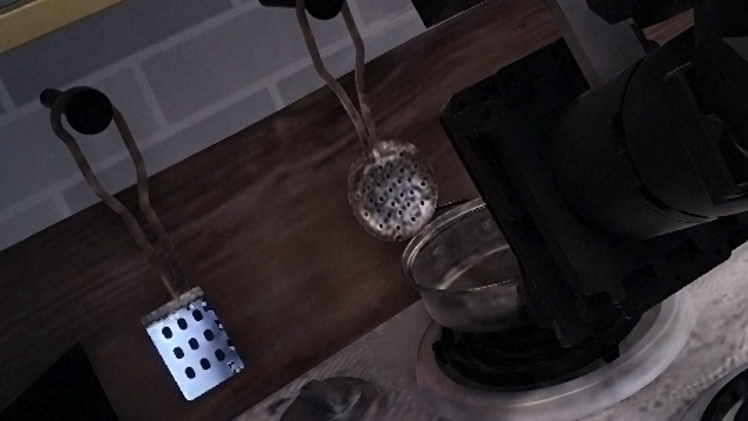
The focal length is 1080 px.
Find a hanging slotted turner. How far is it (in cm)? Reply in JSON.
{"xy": [200, 384], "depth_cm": 47.9}
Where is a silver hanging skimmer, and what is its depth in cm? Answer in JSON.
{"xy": [376, 153], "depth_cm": 50.9}
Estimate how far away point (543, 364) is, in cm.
46.9
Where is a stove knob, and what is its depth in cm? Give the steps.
Location: (316, 396)
Endpoints: (288, 416), (365, 391)
Apparent span = sqrt((365 - 288)^2 + (416 - 391)^2) = 81 px
True span ≈ 3.9 cm
Distance = focal length * true span / apparent span = 1080 * 3.9 / 81 = 52.0 cm
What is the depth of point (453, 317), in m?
0.504
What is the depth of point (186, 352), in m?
0.478
